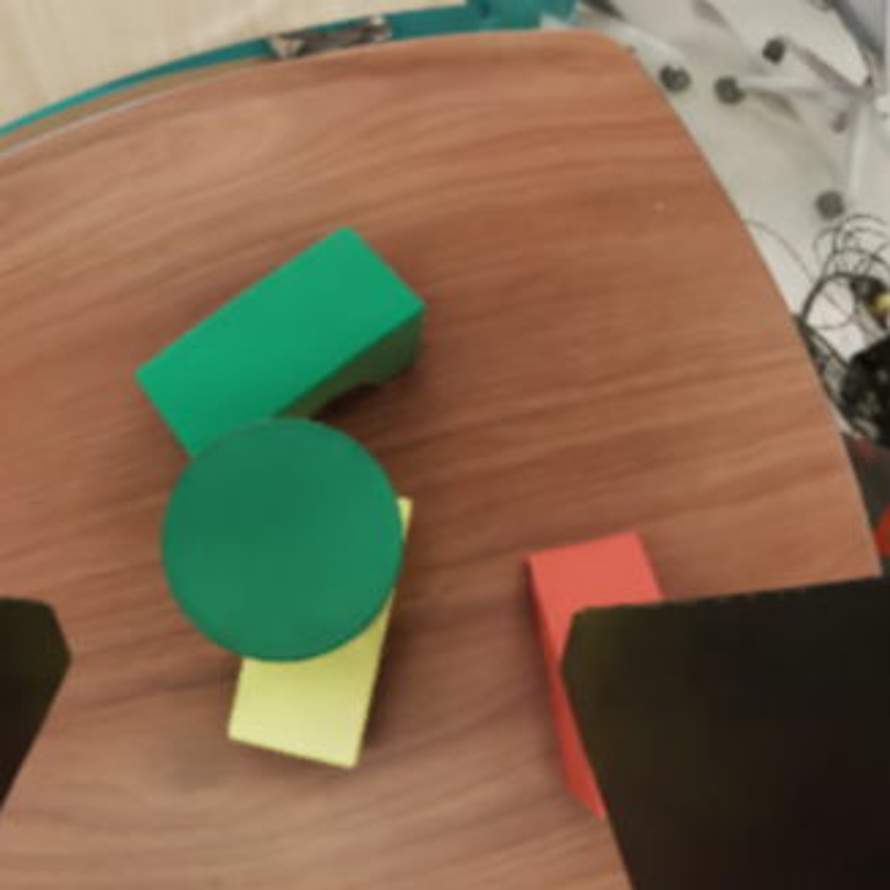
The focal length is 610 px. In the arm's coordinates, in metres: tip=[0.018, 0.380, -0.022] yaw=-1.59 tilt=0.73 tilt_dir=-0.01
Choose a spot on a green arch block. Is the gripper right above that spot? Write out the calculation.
Green arch block: at (355, 303)
Where the gripper would land: (328, 632)
Error right in the image ≈ 0.006 m
Error up in the image ≈ 0.070 m
Image right, in the arm's axes = (cos(yaw), sin(yaw)) = (cos(-1.59), sin(-1.59)) = (-0.019, -1.000)
Image up, in the arm's axes = (-sin(yaw), cos(yaw)) = (1.000, -0.019)
Move = error right · image right + error up · image up = 0.006 · (-0.019, -1.000) + 0.070 · (1.000, -0.019) = (0.070, -0.007) m
New position = tip + move = (0.018, 0.380) + (0.070, -0.007) = (0.088, 0.373) m
Distance to move = √(0.070² + (-0.007)²) = 0.070 m
Lined up (within 0.02 m)? 0.070 ≥ 0.02, so no
